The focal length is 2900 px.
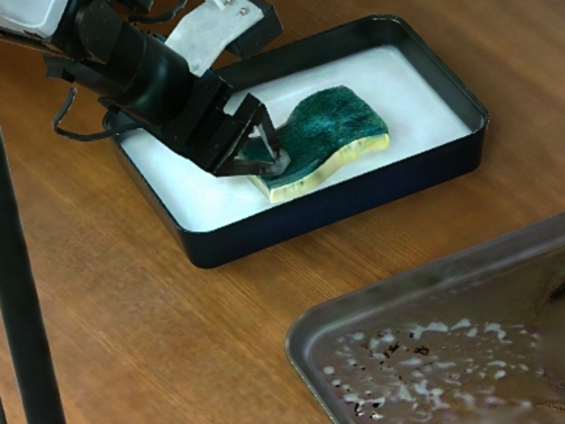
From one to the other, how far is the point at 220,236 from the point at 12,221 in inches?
21.98

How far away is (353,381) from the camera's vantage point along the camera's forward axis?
6.849 feet

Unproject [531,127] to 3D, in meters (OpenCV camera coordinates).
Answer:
(0.198, -0.067, 2.304)

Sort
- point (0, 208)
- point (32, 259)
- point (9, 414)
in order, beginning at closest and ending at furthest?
point (0, 208), point (9, 414), point (32, 259)

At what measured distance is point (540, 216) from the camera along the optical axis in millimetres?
2217

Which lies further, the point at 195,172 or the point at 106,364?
the point at 195,172

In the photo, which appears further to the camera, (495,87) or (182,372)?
(495,87)

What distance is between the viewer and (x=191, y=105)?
214.5 cm

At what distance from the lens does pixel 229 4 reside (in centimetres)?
216.9

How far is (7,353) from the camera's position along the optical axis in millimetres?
2151

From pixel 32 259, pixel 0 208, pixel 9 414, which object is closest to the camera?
pixel 0 208

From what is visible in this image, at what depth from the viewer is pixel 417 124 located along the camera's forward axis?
230.1cm

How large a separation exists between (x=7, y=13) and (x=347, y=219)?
383mm

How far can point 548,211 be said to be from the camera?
7.286ft

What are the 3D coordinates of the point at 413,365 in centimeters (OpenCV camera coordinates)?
(9.5, 11.1, 209.5)

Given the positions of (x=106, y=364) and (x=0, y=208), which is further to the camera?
(x=106, y=364)

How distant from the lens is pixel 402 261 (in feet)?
7.189

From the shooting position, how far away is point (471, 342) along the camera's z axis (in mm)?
2108

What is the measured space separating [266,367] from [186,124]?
189 millimetres

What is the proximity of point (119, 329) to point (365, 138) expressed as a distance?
25.9cm

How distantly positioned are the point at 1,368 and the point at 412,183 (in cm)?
35.2

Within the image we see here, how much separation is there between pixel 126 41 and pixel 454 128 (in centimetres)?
31.9

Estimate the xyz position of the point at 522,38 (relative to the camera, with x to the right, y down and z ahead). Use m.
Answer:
(0.198, -0.143, 2.397)
